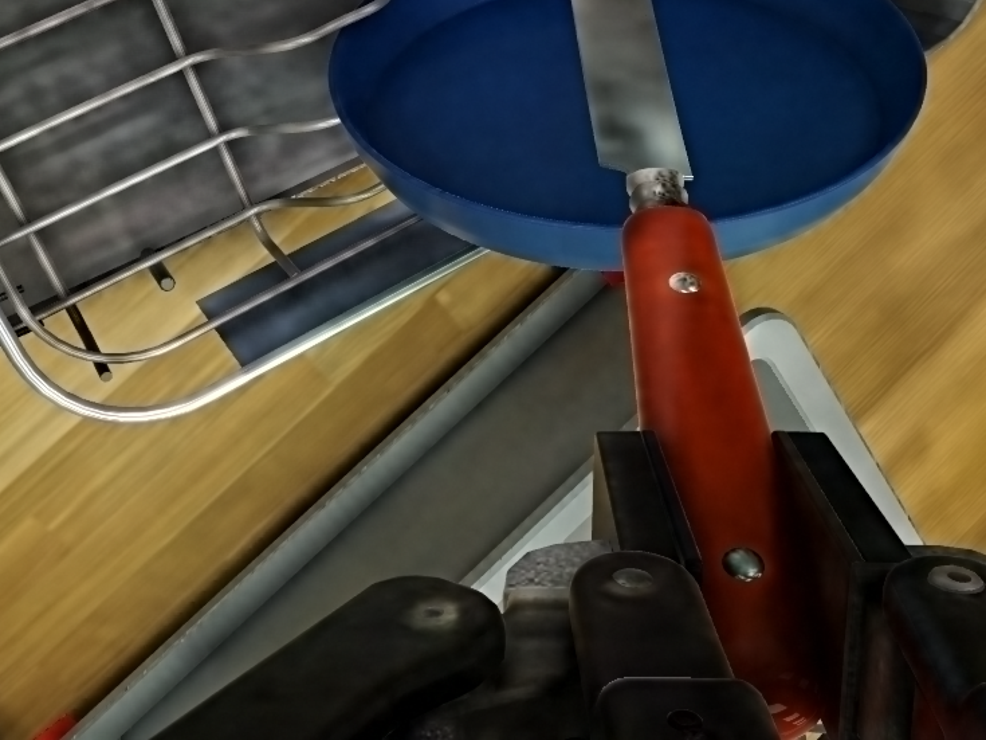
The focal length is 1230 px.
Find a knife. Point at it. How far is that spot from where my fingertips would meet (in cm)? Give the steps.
Where the fingertips would meet: at (707, 501), depth ~ 16.0 cm
Knife: at (734, 458), depth ~ 15.0 cm
Forward = object depth - fingertip depth = 15.0 - 16.0 = -1.0 cm
Right of the fingertips ~ 0.1 cm
Down from the fingertips ~ -0.7 cm
Straight-line distance = sqrt(forward**2 + right**2 + down**2) = sqrt((-1.0)**2 + 0.1**2 + (-0.7)**2) = 1.2 cm
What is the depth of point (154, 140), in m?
0.458
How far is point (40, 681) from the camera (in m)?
0.533
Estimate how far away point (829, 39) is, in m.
0.424
